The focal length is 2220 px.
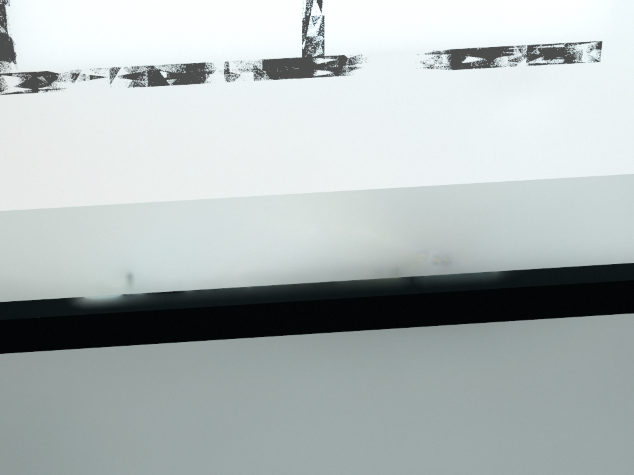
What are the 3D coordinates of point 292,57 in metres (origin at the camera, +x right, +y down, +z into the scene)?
(-0.033, -0.242, 2.989)

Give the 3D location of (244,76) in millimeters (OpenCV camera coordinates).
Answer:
(-98, -218, 3001)

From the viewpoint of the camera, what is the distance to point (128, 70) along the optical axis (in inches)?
117.17

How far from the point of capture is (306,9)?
9.648 feet

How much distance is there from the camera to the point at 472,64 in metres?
3.02

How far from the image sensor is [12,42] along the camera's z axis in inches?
115.32

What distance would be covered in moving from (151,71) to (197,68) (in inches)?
2.43

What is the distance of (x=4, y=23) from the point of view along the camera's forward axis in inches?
114.54

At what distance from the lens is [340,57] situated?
9.828 feet

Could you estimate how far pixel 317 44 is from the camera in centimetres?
297.8

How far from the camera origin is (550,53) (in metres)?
3.02

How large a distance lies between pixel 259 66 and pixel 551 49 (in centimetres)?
40.0

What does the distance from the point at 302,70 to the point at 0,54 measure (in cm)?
40.5

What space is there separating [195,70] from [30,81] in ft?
0.73

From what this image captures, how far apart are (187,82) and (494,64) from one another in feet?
1.37

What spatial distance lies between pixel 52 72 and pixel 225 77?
0.23 meters

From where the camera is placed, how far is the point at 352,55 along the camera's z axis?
2995 mm

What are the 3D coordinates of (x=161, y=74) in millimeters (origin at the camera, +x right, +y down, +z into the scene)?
(-210, -220, 2985)
